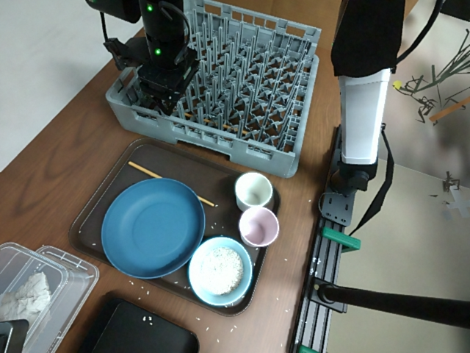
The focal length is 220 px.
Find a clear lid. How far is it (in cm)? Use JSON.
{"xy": [95, 271], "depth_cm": 44.0}
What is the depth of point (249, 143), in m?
0.48
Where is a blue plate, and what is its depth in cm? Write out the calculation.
Position in the image: (170, 235)
Edge pixels: (119, 194), (186, 261)
Size in pixels = √((186 − 119)² + (261 − 194)²) = 95 px
Real size ≈ 20.1 cm
Distance from the camera = focal length × real size / size in pixels = 220 × 20.1 / 95 = 46.5 cm
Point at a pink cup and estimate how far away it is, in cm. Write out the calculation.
Position in the image: (261, 232)
Edge pixels: (239, 226), (278, 226)
Size in pixels = 278 − 239 = 39 px
Real size ≈ 8.1 cm
Distance from the camera = focal length × real size / size in pixels = 220 × 8.1 / 39 = 45.7 cm
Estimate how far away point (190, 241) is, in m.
0.47
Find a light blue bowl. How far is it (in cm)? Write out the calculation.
Position in the image: (247, 277)
Edge pixels: (189, 271), (251, 271)
Size in pixels = 251 − 189 = 62 px
Real size ≈ 12.0 cm
Distance from the camera = focal length × real size / size in pixels = 220 × 12.0 / 62 = 42.6 cm
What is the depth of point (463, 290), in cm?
120.9
